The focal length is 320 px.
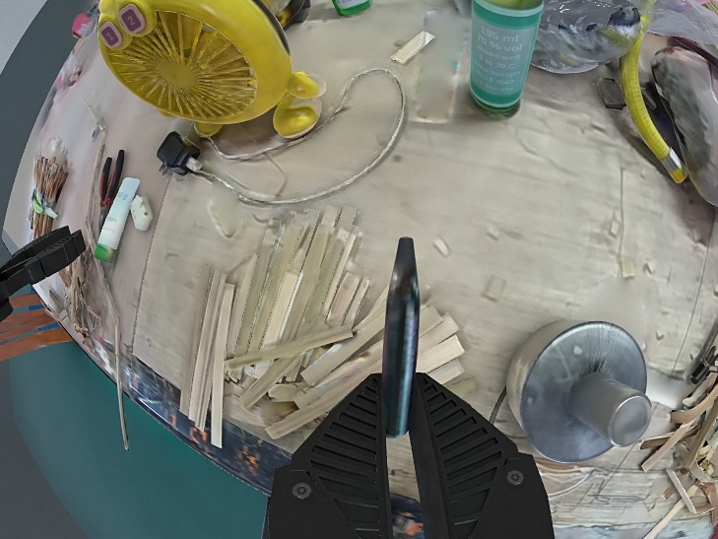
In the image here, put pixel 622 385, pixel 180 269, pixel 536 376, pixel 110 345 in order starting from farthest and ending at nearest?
pixel 110 345, pixel 180 269, pixel 536 376, pixel 622 385

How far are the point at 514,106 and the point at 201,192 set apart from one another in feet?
1.137

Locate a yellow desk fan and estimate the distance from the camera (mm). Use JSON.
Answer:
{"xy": [183, 22], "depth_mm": 171}

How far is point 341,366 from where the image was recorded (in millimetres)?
255

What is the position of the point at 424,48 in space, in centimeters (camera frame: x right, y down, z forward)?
(7.0, -23.6, 27.7)

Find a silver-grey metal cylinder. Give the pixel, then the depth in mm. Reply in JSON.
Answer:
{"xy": [528, 382], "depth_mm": 172}

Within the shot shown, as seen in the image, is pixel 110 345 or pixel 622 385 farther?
pixel 110 345

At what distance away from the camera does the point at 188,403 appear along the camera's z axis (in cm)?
30.4

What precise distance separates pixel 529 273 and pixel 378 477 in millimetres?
215

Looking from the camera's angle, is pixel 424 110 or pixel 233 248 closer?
pixel 424 110

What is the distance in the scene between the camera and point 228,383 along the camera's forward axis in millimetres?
294

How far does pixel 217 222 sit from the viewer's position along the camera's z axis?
319 millimetres

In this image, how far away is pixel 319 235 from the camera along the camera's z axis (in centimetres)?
27.8

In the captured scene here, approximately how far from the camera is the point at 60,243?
257 mm

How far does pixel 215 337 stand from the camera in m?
0.301

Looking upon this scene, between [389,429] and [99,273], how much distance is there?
495mm

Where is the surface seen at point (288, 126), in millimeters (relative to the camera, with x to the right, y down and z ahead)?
(-69, -139, 283)

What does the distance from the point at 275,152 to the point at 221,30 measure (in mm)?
152

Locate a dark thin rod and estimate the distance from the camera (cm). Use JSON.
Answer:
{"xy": [394, 350], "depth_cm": 9.5}

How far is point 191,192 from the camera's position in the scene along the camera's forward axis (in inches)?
13.25
